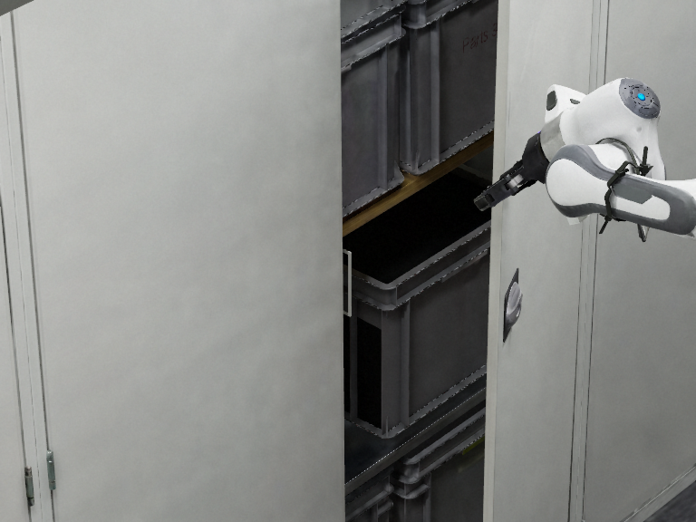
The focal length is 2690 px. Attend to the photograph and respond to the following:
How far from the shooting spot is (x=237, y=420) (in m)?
4.145

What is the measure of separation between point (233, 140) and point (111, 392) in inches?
15.94

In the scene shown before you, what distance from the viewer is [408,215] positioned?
466.3 cm

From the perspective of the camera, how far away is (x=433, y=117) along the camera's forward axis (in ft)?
14.178

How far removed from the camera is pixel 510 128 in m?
3.963

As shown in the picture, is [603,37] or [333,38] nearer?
[333,38]

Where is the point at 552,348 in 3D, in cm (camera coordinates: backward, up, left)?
(-461.4, -15.0, -35.1)

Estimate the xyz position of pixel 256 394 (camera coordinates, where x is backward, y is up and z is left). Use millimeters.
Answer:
(-4156, -207, 142)

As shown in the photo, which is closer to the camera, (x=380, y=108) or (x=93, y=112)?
(x=93, y=112)

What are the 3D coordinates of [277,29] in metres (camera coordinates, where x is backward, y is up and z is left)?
(-3.867, 0.333, 0.101)

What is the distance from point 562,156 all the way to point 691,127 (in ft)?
4.169

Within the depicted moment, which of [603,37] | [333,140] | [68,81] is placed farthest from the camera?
[603,37]

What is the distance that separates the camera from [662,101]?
15.697 feet

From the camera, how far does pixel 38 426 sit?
3789 millimetres

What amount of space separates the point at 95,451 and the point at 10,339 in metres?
0.308

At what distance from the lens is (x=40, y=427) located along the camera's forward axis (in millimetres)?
3793

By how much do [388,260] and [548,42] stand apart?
1.862ft

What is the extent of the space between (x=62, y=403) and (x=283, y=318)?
0.460 meters

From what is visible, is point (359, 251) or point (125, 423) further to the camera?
point (359, 251)

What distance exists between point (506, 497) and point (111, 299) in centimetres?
90.4

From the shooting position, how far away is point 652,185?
3.575 meters

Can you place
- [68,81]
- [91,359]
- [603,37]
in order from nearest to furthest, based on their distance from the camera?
[68,81], [91,359], [603,37]

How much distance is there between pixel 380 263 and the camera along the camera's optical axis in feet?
14.876
